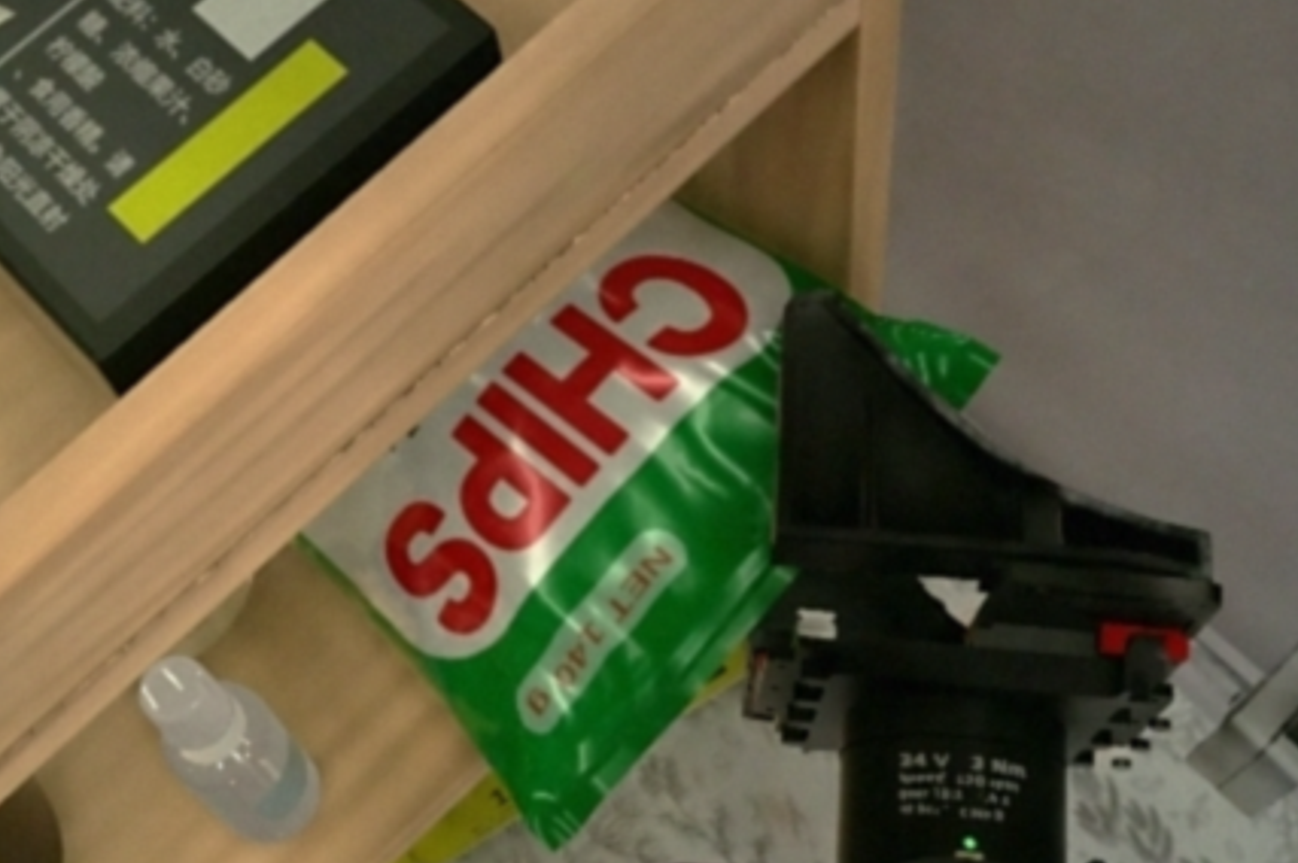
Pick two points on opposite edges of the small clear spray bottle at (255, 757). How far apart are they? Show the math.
Real size ≈ 3.1 cm
Edge pixels: (206, 806), (285, 728)
Apparent size = √((285 - 206)² + (806 - 728)²) = 111 px
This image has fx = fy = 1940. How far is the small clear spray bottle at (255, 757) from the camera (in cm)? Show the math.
Distance = focal length × real size / apparent size = 1940 × 3.1 / 111 = 54.2 cm
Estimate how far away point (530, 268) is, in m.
0.401
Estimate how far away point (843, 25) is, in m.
0.426
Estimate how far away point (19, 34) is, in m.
0.392
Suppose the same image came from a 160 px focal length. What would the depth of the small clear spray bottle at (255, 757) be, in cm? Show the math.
Distance = focal length × real size / apparent size = 160 × 3.1 / 111 = 4.5 cm
